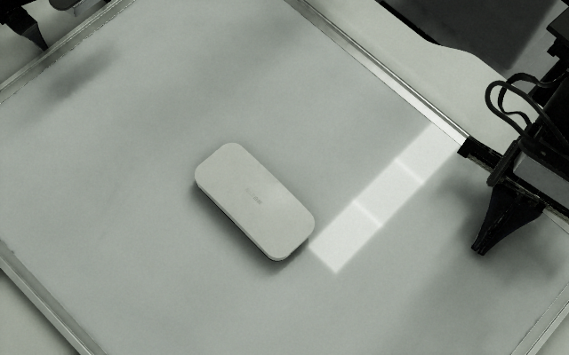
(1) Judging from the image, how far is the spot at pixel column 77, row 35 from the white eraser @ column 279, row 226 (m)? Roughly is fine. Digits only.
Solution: 0.33
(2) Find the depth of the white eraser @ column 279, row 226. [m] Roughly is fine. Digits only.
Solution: 0.66
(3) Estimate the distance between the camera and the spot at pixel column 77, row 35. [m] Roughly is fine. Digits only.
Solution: 0.77
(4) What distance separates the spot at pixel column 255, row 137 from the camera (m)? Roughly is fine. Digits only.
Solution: 0.73
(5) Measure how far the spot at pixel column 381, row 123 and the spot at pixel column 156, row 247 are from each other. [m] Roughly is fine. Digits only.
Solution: 0.27
